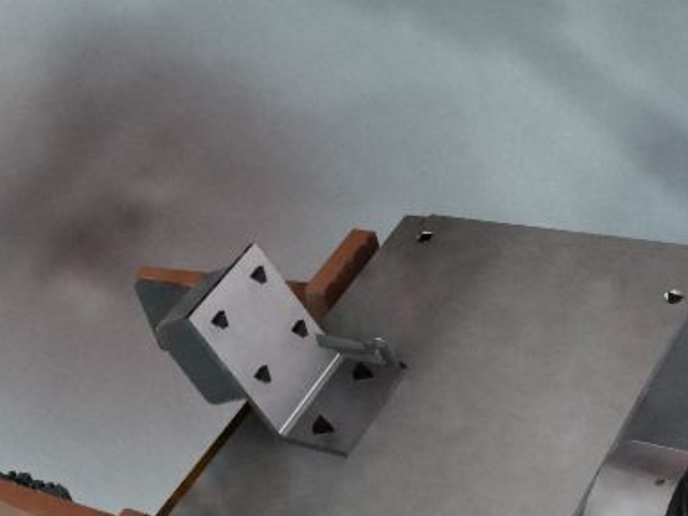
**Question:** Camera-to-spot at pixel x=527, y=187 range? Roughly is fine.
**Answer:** The spot at pixel x=527, y=187 appears at a camera distance of 42 in.

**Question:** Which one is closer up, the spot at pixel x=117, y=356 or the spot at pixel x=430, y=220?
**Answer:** The nearer to the camera, of the spot at pixel x=117, y=356 and the spot at pixel x=430, y=220, is the spot at pixel x=430, y=220.

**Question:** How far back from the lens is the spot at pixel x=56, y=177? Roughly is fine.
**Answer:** Looking through the camera, the spot at pixel x=56, y=177 is about 36 in away.

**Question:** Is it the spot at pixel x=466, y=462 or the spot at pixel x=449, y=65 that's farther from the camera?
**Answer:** From the camera's viewpoint, the farther of the spot at pixel x=466, y=462 and the spot at pixel x=449, y=65 is the spot at pixel x=449, y=65.

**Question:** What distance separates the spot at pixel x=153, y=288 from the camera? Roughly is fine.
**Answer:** As far as I can tell, the spot at pixel x=153, y=288 is 15 in from the camera.

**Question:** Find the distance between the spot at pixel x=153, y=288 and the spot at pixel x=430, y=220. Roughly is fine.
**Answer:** Straight-line distance, the spot at pixel x=153, y=288 to the spot at pixel x=430, y=220: 3 in.

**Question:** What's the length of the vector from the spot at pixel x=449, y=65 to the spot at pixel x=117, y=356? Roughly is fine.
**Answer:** Measured in 3D, the distance from the spot at pixel x=449, y=65 to the spot at pixel x=117, y=356 is 16 in.

